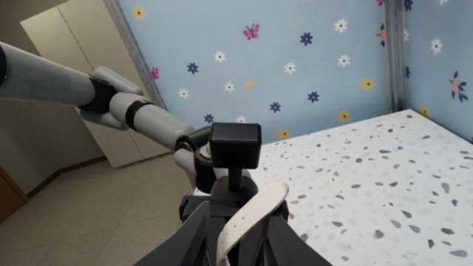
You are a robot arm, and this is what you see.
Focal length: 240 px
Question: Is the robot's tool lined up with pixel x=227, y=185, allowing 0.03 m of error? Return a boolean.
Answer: false

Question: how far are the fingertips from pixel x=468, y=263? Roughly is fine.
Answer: 41 cm

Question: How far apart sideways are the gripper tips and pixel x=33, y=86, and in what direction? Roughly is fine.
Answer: left: 30 cm

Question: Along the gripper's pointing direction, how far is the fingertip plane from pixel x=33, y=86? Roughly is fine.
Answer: 25 cm

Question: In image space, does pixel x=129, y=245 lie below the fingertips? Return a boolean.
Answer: true

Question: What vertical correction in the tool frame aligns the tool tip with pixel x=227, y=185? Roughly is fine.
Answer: down: 7 cm

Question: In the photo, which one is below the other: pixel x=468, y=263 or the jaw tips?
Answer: pixel x=468, y=263

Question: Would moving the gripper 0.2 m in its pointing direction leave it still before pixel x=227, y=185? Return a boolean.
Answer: false

